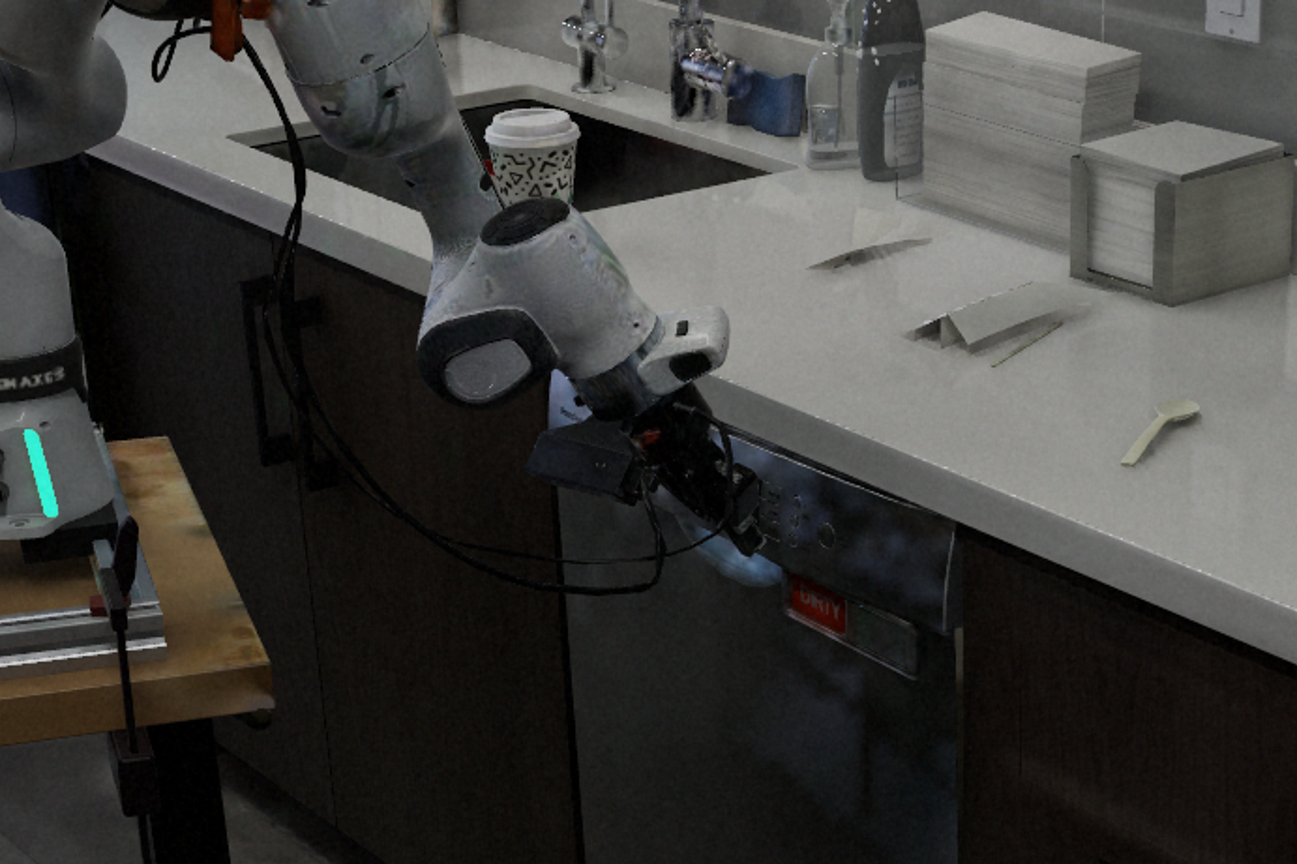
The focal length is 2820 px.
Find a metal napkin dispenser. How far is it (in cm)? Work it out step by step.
Location: (1219, 240)
Edges: (1182, 182), (1183, 305)
Apparent span = √((1183 − 1182)² + (305 − 182)²) = 123 px
Actual span ≈ 11.5 cm
Distance = focal length × actual span ÷ apparent span = 2820 × 11.5 ÷ 123 = 263.7 cm
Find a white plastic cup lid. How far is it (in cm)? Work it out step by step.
Location: (512, 132)
Edges: (487, 128), (579, 128)
Apparent span = 579 − 487 = 92 px
Actual span ≈ 8.8 cm
Distance = focal length × actual span ÷ apparent span = 2820 × 8.8 ÷ 92 = 269.7 cm
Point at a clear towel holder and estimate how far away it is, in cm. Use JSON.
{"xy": [977, 160], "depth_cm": 280.5}
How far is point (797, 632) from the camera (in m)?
2.421
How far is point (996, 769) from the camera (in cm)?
226.5
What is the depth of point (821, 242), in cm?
278.6
